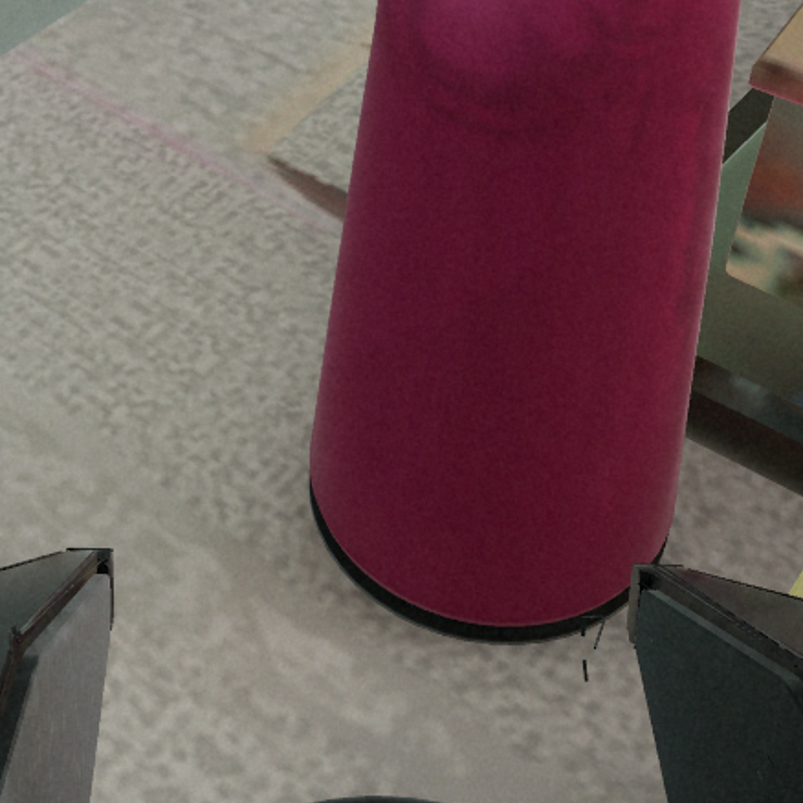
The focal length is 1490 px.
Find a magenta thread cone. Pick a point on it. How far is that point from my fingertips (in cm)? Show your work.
Where the fingertips would meet: at (368, 586), depth ≈ 10.5 cm
Magenta thread cone: at (510, 288), depth ≈ 22.3 cm
Ahead = object depth - fingertip depth = 22.3 - 10.5 = 11.8 cm
Right of the fingertips ≈ 3.5 cm
Down from the fingertips ≈ -1.3 cm
Total distance = √(ahead² + right² + down²) = √(11.8² + 3.5² + (-1.3)²) = 12.4 cm
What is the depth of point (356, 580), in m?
0.282
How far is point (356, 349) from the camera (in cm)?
25.3
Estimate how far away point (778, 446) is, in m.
0.289
